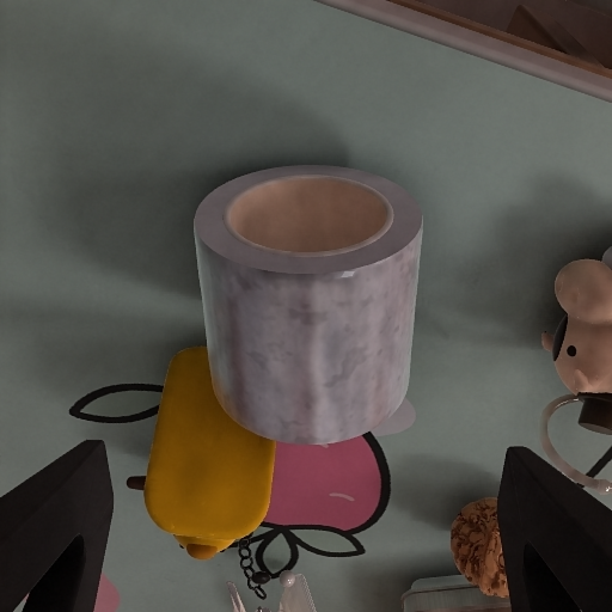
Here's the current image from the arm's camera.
Pixel (x=182, y=7) sits 144 millimeters from the camera.
From the lens, pixel (x=18, y=453) is about 220 millimeters away.
Along the camera's viewing axis, the tape roll located at (x=314, y=368) is 138 millimeters out.
Pixel (x=7, y=254) lies at roughly 178 millimeters from the camera.
Of pixel (x=11, y=467) and pixel (x=347, y=181), the one farther from the camera is pixel (x=11, y=467).
A string stretched from pixel (x=347, y=181) to the tape roll located at (x=314, y=368) would measure 43 millimeters.
Between pixel (x=159, y=350) and pixel (x=323, y=427), the one that comes first in depth is pixel (x=323, y=427).
Measured in 3D, the distance from pixel (x=7, y=254) to pixel (x=182, y=7) is 76 millimeters.
